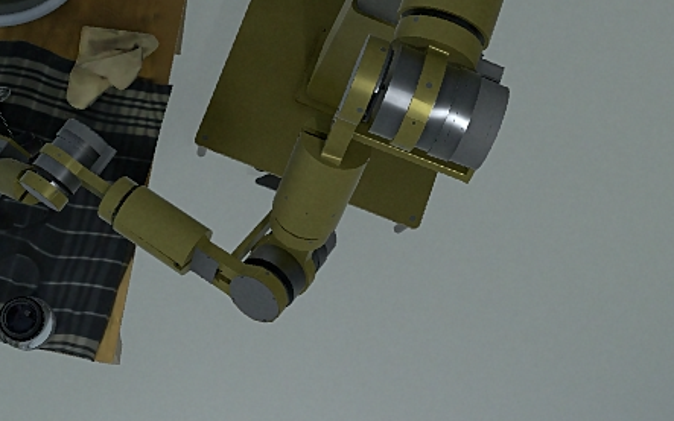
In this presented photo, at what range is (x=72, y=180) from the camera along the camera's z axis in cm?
137.9

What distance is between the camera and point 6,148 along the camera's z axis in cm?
150.3

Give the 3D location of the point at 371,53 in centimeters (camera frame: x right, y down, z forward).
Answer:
(3.5, -15.7, 111.8)

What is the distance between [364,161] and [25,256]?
2.458ft

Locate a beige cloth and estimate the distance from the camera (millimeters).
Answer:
(93,67), 1789 millimeters

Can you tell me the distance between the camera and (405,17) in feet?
3.806

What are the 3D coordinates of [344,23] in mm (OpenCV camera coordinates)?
(13, -321, 1909)

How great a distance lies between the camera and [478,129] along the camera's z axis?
112.3 centimetres

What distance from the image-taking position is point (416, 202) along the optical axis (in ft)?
7.689

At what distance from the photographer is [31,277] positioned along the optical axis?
1.745m

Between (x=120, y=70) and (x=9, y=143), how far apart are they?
335 millimetres

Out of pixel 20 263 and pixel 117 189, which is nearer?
pixel 117 189

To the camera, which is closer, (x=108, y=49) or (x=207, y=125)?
(x=108, y=49)

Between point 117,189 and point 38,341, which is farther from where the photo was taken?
point 38,341

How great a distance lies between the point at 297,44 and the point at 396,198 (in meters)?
0.387

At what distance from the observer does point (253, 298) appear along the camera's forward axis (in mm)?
1353

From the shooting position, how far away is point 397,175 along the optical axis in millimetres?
2348

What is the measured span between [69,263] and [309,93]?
2.439 ft
